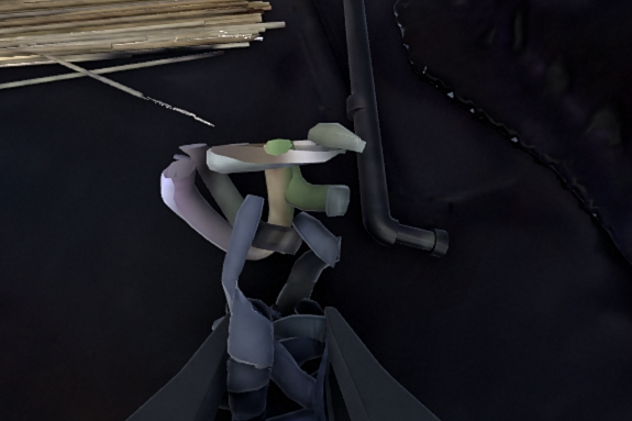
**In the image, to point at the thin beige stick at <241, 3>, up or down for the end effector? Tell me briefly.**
Looks like up.

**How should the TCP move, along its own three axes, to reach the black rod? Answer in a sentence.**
The move is 0.066m to the right, 0.004m up and 0.039m forward.

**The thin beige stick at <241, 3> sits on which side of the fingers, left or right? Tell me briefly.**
Left, that's it.

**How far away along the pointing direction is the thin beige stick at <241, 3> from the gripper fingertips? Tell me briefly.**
0.145m ahead.

